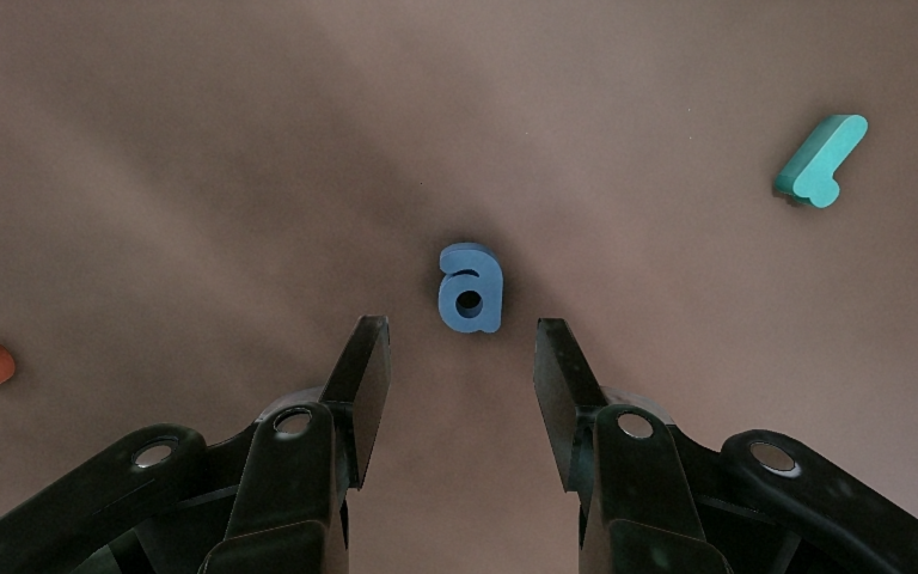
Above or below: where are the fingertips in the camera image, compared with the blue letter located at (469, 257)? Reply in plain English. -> In the camera image, the fingertips are below the blue letter located at (469, 257).
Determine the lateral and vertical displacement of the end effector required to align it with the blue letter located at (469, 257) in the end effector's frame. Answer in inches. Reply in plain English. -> To center the blue letter located at (469, 257) on the tool axis, the gripper moves 0.1 inches right and 0.6 inches up.
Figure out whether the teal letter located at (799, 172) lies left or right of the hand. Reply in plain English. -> Horizontally, the teal letter located at (799, 172) is offset from the gripper to the right.
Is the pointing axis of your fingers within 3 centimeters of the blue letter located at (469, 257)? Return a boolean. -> True
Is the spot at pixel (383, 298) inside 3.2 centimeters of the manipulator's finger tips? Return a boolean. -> False
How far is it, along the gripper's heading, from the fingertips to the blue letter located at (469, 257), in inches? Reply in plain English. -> The gripper's remaining advance to be level with the blue letter located at (469, 257) is 1.3 inches.
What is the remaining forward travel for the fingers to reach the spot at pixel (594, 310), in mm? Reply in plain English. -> Measured along the approach axis, the fingertips are short of the spot at pixel (594, 310) by 42 millimeters.
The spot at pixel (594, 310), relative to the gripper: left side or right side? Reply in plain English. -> The side of the gripper that the spot at pixel (594, 310) is on is the right.
